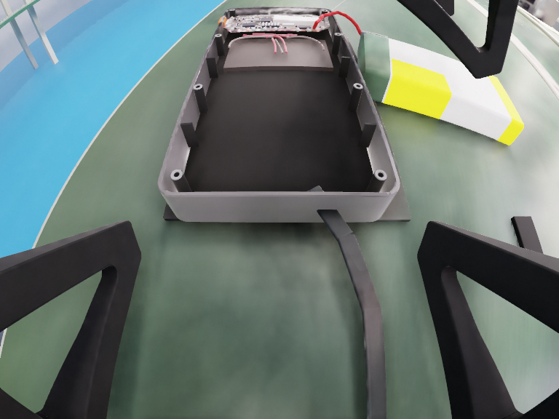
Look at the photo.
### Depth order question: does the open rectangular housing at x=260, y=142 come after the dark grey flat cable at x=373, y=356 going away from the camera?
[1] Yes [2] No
1

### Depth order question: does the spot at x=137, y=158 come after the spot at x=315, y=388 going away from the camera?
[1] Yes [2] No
1

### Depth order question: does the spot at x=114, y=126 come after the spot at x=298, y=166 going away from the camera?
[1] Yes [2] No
1

